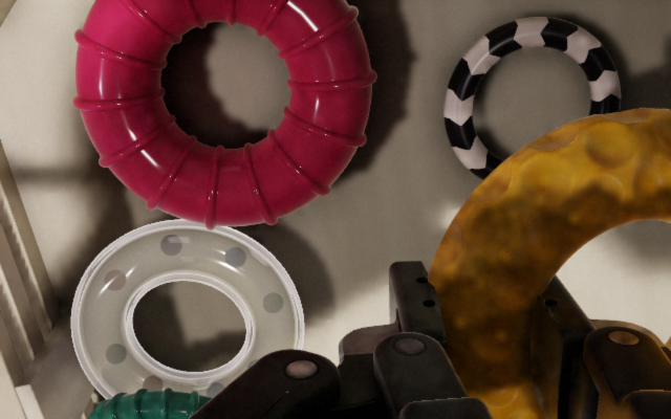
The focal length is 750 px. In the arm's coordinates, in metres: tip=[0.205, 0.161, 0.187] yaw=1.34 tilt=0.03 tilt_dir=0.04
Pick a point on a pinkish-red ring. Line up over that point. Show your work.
Pinkish-red ring: at (117, 42)
Where the gripper would land: (408, 165)
Gap right in the picture ≈ -0.091 m
Gap up in the picture ≈ 0.049 m
Picture right, in the arm's axes = (cos(yaw), sin(yaw)) = (cos(1.34), sin(1.34)) = (0.229, 0.973)
Picture up, in the arm's axes = (-sin(yaw), cos(yaw)) = (-0.973, 0.229)
Move = gap right × picture right + gap up × picture up = -0.091 × (0.229, 0.973) + 0.049 × (-0.973, 0.229) = (-0.069, -0.077) m
New position = tip + move = (0.205, 0.161) + (-0.069, -0.077) = (0.136, 0.084) m
Distance to move = √((-0.069)² + (-0.077)²) = 0.103 m
Already lined up (within 0.02 m)? 0.103 ≥ 0.02, so no
